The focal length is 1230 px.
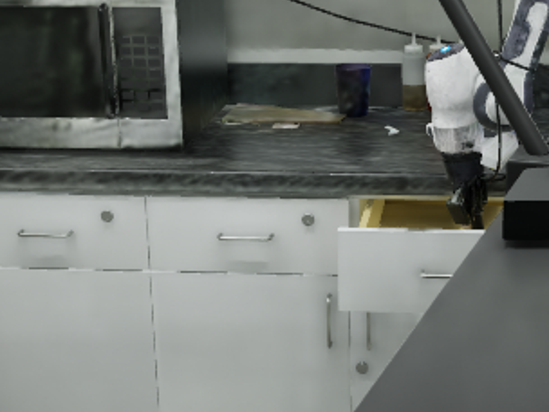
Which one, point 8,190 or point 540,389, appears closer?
point 540,389

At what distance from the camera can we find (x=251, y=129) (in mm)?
2697

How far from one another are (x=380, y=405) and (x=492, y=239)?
1.448 ft

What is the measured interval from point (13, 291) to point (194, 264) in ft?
1.25

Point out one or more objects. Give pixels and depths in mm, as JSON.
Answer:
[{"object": "base cabinet door", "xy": [241, 331], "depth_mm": 2462}, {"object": "drawer", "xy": [233, 232], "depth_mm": 2405}, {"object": "microwave", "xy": [35, 40], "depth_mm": 2481}]

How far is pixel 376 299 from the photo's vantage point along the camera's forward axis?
2191 millimetres

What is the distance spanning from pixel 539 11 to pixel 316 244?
66.9cm

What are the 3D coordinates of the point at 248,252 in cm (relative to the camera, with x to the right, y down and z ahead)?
(-5.1, 9.1, 241.2)

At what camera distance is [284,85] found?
290.9 cm

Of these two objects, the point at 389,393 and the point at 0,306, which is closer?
the point at 389,393

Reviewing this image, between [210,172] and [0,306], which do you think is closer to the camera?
[210,172]

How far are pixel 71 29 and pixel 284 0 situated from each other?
1.980 ft

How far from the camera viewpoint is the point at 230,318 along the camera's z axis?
8.063 ft

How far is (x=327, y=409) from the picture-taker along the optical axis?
2.48m

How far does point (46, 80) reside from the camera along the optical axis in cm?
250.1

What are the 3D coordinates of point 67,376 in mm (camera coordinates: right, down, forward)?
(-425, 352, 2554)

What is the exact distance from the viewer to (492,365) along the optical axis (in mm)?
1034

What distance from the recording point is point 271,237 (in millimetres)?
2374
